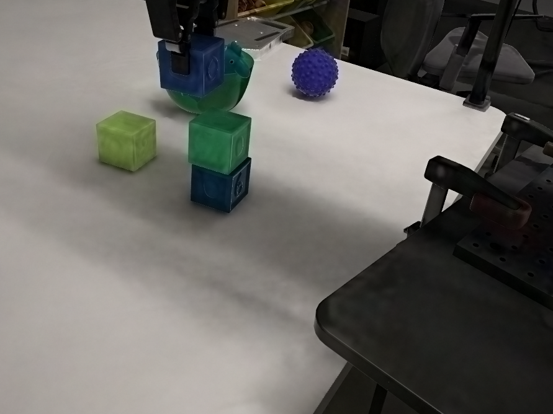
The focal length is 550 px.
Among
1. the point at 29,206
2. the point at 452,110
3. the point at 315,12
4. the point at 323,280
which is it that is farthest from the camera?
the point at 315,12

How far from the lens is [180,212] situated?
668 mm

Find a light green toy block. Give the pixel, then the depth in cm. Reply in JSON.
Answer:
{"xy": [126, 138], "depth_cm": 71.1}

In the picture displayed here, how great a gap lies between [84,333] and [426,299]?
0.30m

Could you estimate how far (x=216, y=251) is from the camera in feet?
2.01

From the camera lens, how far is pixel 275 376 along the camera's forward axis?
477 mm

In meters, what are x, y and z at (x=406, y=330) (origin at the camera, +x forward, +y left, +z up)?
(0.389, -0.093, -0.089)

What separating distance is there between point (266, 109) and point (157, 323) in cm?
51.5

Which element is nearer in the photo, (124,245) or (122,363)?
(122,363)

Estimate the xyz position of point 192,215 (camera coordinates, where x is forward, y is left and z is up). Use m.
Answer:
(0.665, 0.099, -0.010)

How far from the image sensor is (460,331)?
392 mm

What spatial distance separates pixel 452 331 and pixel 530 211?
0.15 metres

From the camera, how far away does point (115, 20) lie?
4.149 feet

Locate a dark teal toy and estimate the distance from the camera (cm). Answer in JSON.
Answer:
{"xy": [234, 61], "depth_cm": 81.7}

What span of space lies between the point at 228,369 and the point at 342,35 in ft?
7.15

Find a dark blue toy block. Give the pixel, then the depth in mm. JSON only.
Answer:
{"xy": [206, 188], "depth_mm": 668}

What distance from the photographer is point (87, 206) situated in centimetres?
66.2

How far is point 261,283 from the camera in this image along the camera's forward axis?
574 millimetres

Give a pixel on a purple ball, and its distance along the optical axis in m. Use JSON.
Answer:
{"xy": [311, 73], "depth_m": 0.957}

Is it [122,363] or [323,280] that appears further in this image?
[323,280]

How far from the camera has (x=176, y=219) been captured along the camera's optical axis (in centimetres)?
65.6
